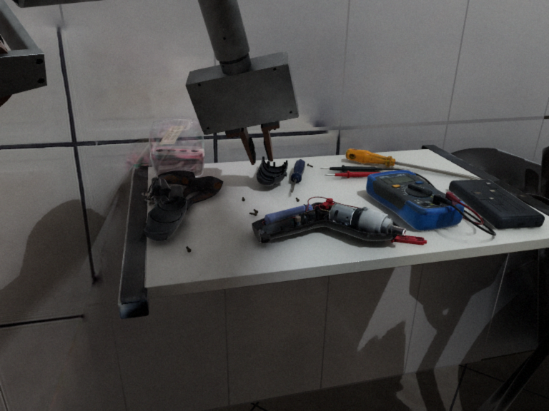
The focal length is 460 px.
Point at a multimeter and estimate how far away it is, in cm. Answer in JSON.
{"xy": [430, 201], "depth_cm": 62.2}
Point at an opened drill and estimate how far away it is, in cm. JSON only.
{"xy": [270, 227], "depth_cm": 57.2}
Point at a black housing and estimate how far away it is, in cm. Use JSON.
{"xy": [269, 172], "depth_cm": 79.7}
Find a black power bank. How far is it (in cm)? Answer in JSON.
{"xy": [504, 216], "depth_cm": 61.3}
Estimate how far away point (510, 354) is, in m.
1.32
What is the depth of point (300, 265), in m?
0.53
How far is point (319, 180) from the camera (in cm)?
77.6
